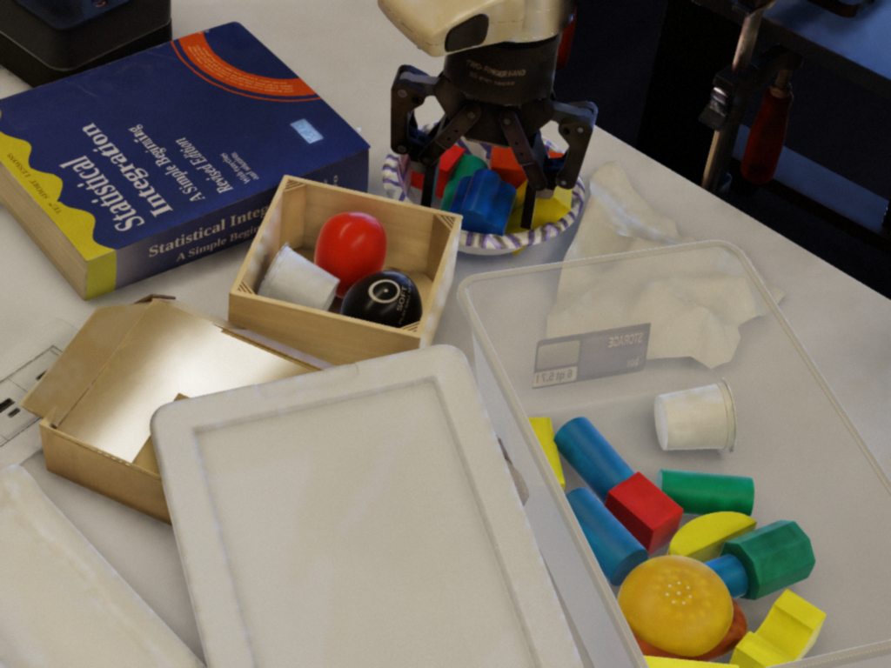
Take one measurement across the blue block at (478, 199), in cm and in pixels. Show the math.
True size ≈ 4.4 cm
Endpoints: (455, 192), (511, 211)
Size in pixels = √((511 - 455)² + (211 - 192)²) = 59 px
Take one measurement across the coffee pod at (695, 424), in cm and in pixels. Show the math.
True size ≈ 4.0 cm
Endpoints: (692, 388), (698, 448)
Size in pixels = √((698 - 692)² + (448 - 388)²) = 60 px
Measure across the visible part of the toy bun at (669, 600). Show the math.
True size ≈ 6.9 cm
Endpoints: (625, 578), (728, 629)
Size in pixels = √((728 - 625)² + (629 - 578)²) = 115 px
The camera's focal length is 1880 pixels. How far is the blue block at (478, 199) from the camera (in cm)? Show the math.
Depth = focal length · true size / size in pixels = 1880 · 4.4 / 59 = 140.2 cm
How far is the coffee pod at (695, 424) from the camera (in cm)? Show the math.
Depth = focal length · true size / size in pixels = 1880 · 4.0 / 60 = 125.3 cm
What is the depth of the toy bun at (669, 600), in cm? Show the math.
Depth = focal length · true size / size in pixels = 1880 · 6.9 / 115 = 112.8 cm
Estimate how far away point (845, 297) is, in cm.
141.0
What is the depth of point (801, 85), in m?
2.912
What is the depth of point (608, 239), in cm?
138.6
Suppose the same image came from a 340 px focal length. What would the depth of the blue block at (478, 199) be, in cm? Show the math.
Depth = focal length · true size / size in pixels = 340 · 4.4 / 59 = 25.4 cm
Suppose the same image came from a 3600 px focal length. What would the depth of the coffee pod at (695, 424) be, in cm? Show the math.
Depth = focal length · true size / size in pixels = 3600 · 4.0 / 60 = 240.0 cm
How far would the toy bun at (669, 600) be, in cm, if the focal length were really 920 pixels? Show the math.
Depth = focal length · true size / size in pixels = 920 · 6.9 / 115 = 55.2 cm
